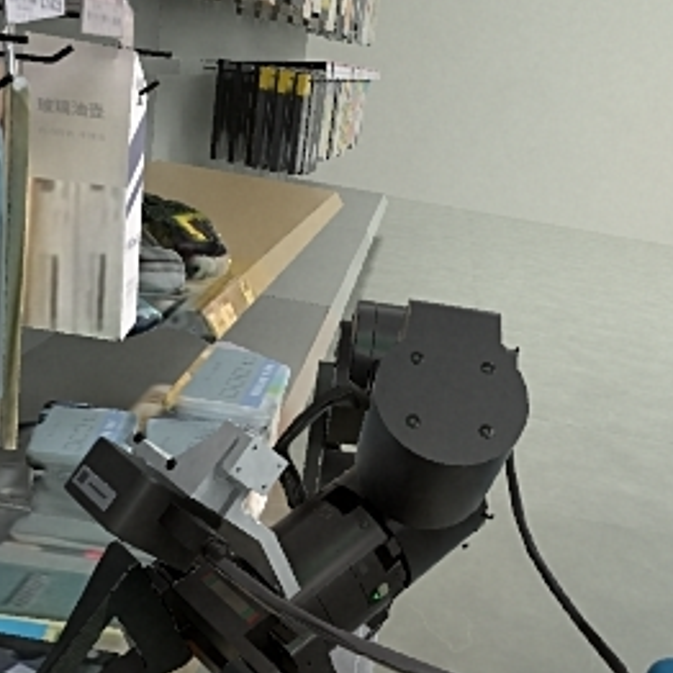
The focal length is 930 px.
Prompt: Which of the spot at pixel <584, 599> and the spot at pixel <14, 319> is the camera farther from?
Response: The spot at pixel <584, 599>

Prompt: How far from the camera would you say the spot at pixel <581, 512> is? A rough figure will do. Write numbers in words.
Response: Five feet

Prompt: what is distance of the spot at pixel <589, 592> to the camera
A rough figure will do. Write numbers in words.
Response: Four feet

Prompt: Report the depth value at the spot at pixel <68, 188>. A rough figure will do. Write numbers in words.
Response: Three feet

